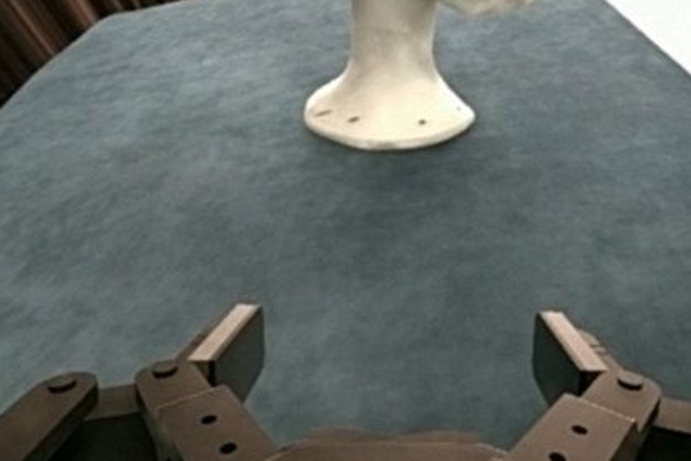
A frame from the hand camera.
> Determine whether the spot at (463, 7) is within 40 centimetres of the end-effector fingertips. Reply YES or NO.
YES.
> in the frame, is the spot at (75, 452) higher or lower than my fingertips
Lower.
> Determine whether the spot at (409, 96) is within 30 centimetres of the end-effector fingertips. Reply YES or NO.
YES.
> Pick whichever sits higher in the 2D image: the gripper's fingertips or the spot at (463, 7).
The spot at (463, 7).
